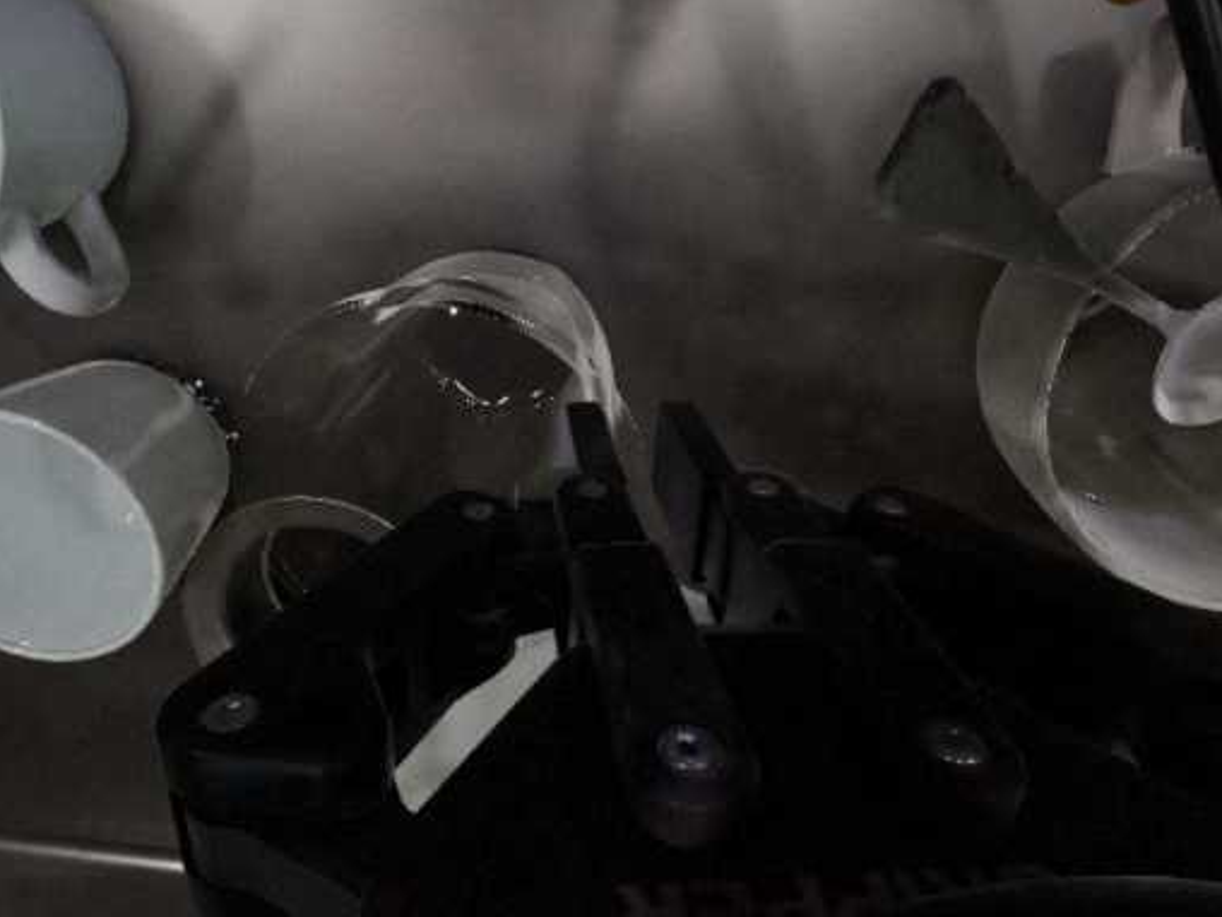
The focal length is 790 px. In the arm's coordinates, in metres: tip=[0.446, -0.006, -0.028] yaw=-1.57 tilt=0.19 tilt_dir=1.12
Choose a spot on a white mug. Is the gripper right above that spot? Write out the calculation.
White mug: at (99, 530)
Where the gripper would land: (624, 427)
Gap right in the image: about -0.155 m
Gap up in the image: about -0.050 m
Image right, in the arm's axes = (cos(yaw), sin(yaw)) = (cos(-1.57), sin(-1.57)) = (0.001, -1.000)
Image up, in the arm's axes = (-sin(yaw), cos(yaw)) = (1.000, 0.001)
Move = gap right * image right + gap up * image up = -0.155 * (0.001, -1.000) + (-0.050) * (1.000, 0.001) = (-0.050, 0.155) m
Target = tip + move = (0.446, -0.006) + (-0.050, 0.155) = (0.396, 0.149) m
Distance to move = sqrt((-0.050)^2 + 0.155^2) = 0.163 m
Lined up (within 0.02 m)? 0.163 >= 0.02, so no
